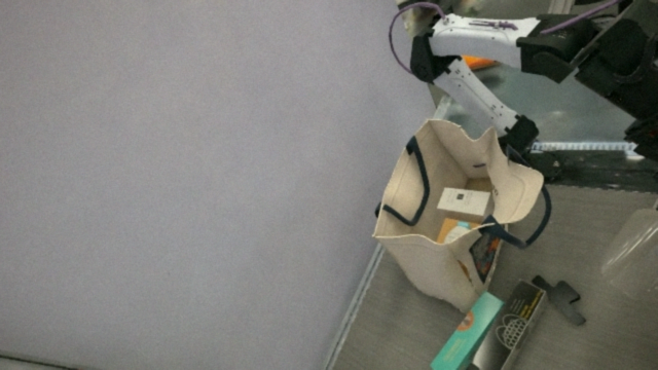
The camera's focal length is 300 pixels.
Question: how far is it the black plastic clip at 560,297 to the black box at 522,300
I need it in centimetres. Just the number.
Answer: 7.2

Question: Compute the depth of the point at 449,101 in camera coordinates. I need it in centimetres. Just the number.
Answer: 104.9

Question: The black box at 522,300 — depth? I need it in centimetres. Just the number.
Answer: 56.3

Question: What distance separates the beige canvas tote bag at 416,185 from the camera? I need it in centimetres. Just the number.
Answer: 70.9

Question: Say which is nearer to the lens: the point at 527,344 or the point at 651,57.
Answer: point at 651,57

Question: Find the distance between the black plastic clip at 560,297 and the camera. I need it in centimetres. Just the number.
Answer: 56.3

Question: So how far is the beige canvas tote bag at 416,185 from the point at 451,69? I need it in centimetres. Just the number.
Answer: 26.4

